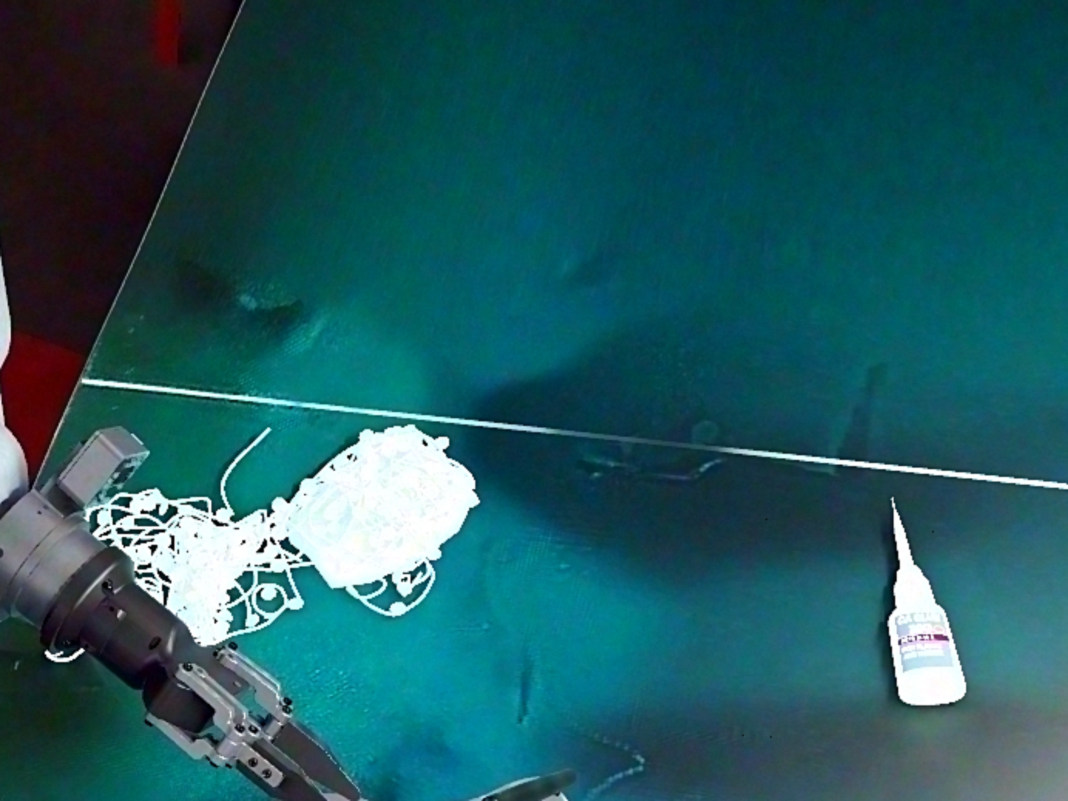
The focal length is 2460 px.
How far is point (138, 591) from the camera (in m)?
1.411
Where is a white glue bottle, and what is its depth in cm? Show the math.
Location: (926, 627)
Edges: (890, 639), (950, 630)
Size in the image = √((950 - 890)² + (639 - 630)²) = 61 px
Actual size ≈ 3.8 cm
Depth = focal length · actual size / size in the image = 2460 · 3.8 / 61 = 153.2 cm
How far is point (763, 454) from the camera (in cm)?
173.9
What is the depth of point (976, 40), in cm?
203.3
